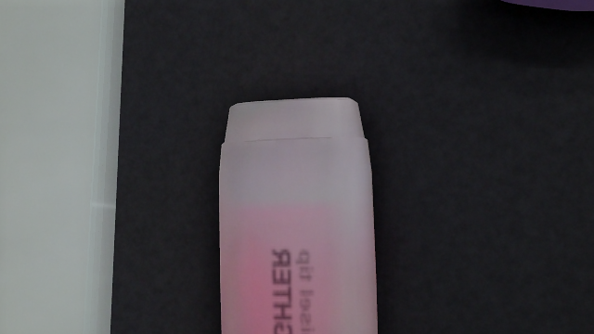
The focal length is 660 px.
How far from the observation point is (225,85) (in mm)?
115

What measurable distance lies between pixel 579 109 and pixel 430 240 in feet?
0.101

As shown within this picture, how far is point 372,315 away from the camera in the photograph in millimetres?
100

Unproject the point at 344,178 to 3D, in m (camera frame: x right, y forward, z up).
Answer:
(0.007, 0.098, -0.002)

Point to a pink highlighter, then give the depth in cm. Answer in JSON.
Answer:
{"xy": [322, 213], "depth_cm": 9.8}

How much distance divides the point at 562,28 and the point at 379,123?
3.2 cm

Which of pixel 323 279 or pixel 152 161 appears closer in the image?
pixel 323 279

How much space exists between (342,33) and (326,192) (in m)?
0.029

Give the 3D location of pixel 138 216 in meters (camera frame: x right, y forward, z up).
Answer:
(-0.028, 0.118, -0.009)

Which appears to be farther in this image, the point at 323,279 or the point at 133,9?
the point at 133,9

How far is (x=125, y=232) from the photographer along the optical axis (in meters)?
0.119

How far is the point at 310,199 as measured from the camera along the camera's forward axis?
9.8 centimetres

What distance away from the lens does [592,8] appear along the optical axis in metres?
0.095

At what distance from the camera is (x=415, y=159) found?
0.108m

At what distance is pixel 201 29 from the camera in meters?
0.116

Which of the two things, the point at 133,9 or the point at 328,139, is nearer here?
the point at 328,139

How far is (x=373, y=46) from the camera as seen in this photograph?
0.110m

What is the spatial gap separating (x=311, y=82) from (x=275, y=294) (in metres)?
0.036
